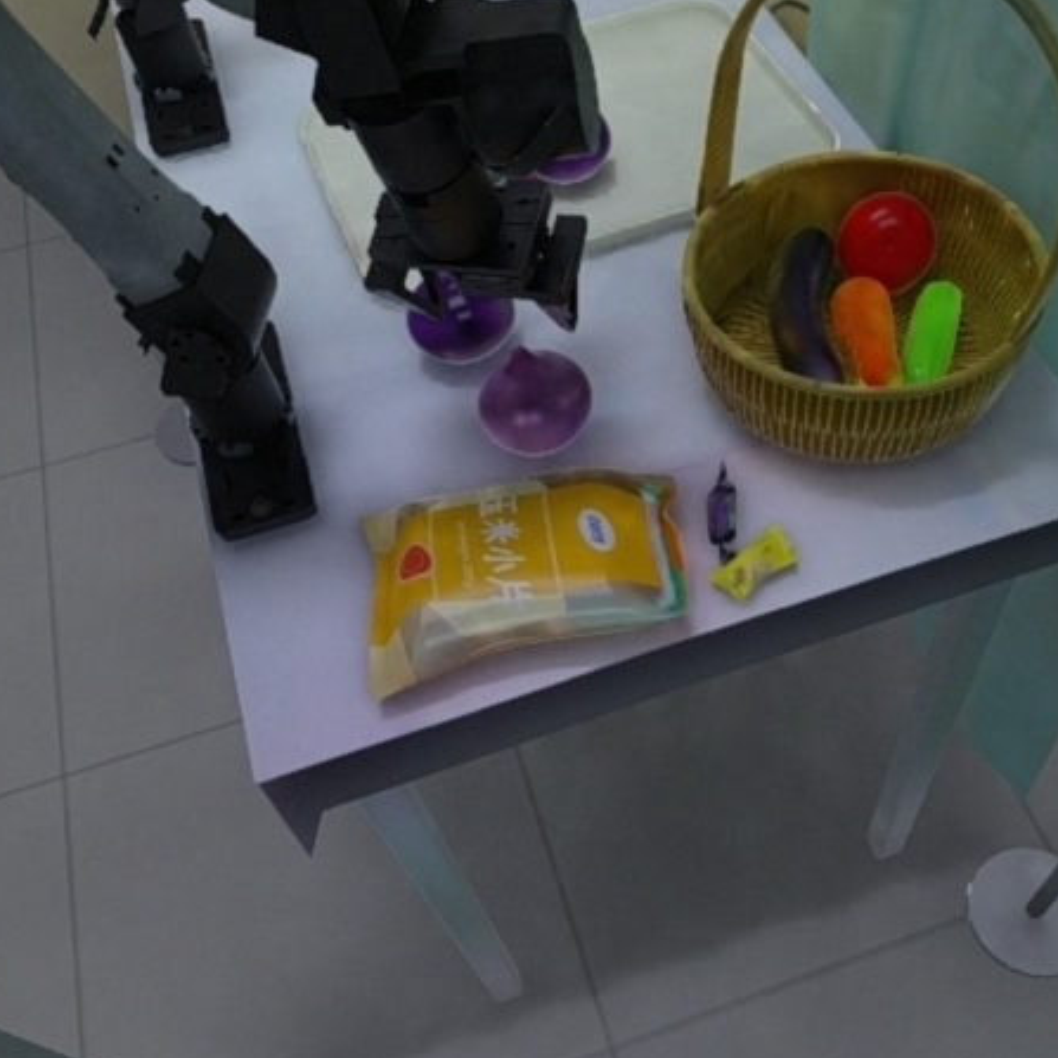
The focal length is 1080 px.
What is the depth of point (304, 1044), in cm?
128.9
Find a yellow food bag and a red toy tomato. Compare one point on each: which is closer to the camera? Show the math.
Yellow food bag: at (521, 552), depth ≈ 67.7 cm
Red toy tomato: at (876, 228), depth ≈ 78.4 cm
Compare the depths: 67.7 < 78.4
Closer: yellow food bag
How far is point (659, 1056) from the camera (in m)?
1.264
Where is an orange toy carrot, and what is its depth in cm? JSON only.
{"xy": [867, 313], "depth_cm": 76.1}
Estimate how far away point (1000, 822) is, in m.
1.393
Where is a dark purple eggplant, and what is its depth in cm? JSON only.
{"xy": [801, 332], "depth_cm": 75.7}
